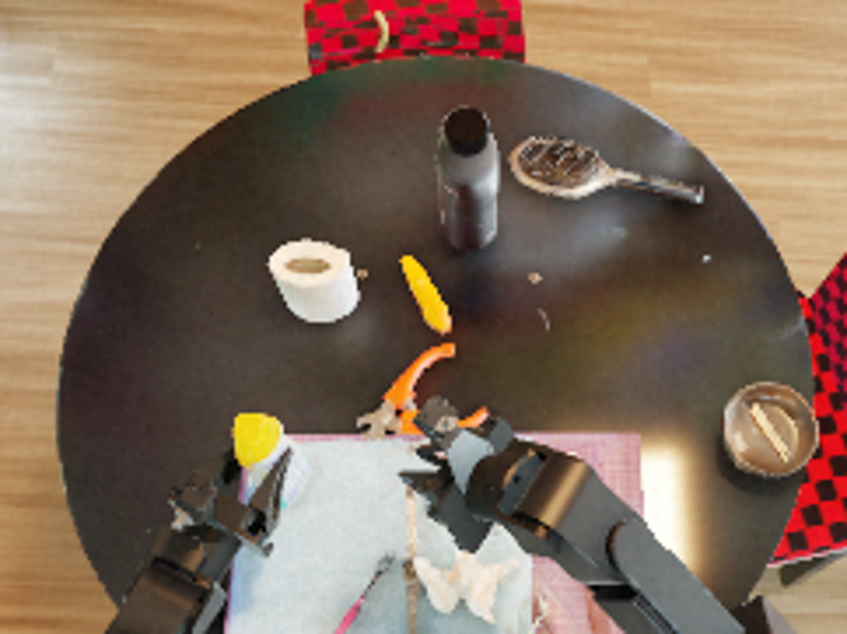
sensor-to-white toilet paper roll distance ... 122 cm
the round brown container grasp width ... 11 cm
the light blue towel camera range ... 113 cm
the round brown container camera distance ... 123 cm
